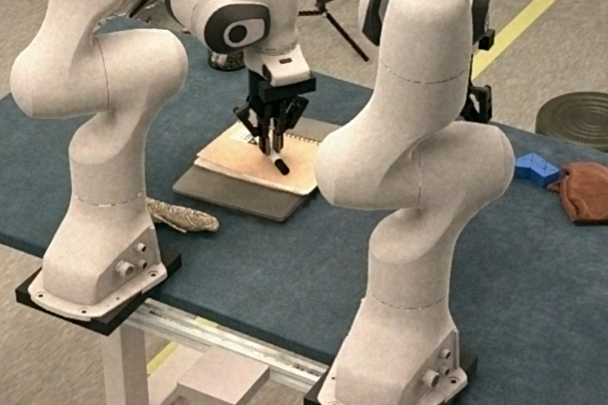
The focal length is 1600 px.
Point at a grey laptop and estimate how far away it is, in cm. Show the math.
Position in the image: (255, 206)
Endpoints: (174, 184), (302, 205)
Size in pixels = √((302 - 174)² + (205 - 184)²) = 130 px
Real size ≈ 21.9 cm
Depth = focal length × real size / size in pixels = 1600 × 21.9 / 130 = 269.5 cm
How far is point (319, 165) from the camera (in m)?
2.050
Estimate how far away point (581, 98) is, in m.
3.416
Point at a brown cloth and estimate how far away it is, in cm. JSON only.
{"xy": [606, 203], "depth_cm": 257.9}
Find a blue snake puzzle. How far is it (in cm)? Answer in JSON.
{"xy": [529, 168], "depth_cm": 266.1}
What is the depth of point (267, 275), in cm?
248.0
